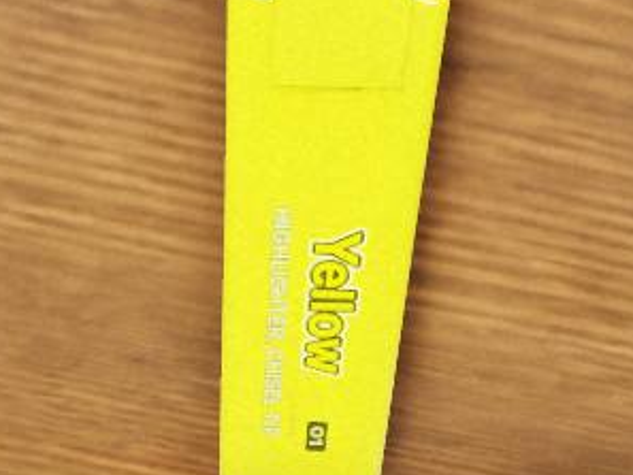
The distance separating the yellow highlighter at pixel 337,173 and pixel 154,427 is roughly 5.8 centimetres.
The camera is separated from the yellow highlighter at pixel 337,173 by 10.8 centimetres.
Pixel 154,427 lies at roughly 14.3 centimetres from the camera.
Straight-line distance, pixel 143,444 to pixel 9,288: 3.4 centimetres.
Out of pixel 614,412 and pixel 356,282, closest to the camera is pixel 356,282.
